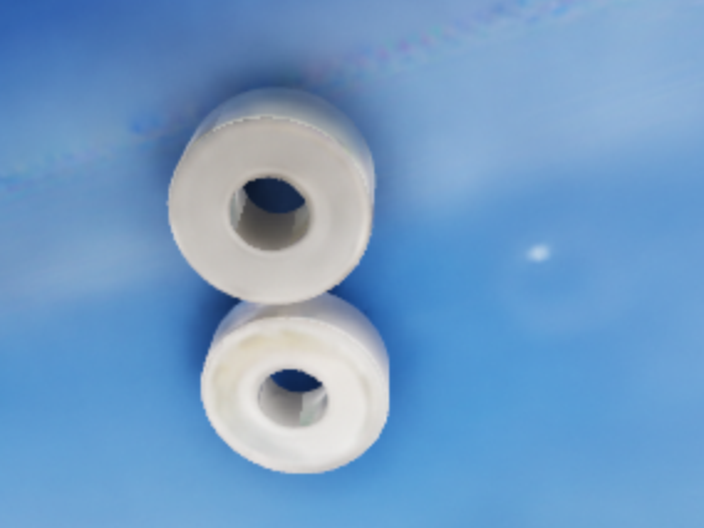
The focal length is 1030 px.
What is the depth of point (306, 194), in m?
0.180
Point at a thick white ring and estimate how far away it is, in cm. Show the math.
Pixel: (350, 363)
Edges: (200, 382), (388, 382)
Size in the image = 388 - 200 = 188 px
Actual size ≈ 3.7 cm
Distance from the camera = focal length · actual size / size in the image = 1030 · 3.7 / 188 = 20.3 cm
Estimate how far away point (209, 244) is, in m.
0.187
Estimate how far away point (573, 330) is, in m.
0.202
